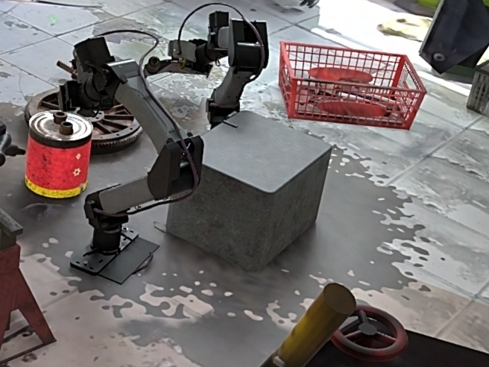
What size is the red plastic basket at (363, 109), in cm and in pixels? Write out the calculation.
Real size: about 45.0 cm
Opposite edges: (278, 79), (427, 93)
Size in the image = sqrt((427 - 278)^2 + (93 - 79)^2) = 150 px
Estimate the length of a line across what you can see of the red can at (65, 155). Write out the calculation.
Real size: about 14.6 cm
Opposite edges: (27, 152), (89, 157)
Size in the image = sqrt((89 - 27)^2 + (157 - 152)^2) = 62 px
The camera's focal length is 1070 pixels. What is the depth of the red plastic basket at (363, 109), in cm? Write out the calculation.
Distance = focal length * real size / size in the image = 1070 * 45.0 / 150 = 321.0 cm
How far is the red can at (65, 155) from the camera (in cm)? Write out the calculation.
Distance = focal length * real size / size in the image = 1070 * 14.6 / 62 = 252.0 cm
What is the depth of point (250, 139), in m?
2.538
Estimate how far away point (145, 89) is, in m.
2.183
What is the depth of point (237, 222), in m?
2.403
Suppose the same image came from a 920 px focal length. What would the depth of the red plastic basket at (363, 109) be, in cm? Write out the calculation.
Distance = focal length * real size / size in the image = 920 * 45.0 / 150 = 276.0 cm
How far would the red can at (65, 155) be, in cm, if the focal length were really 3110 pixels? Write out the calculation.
Distance = focal length * real size / size in the image = 3110 * 14.6 / 62 = 732.4 cm
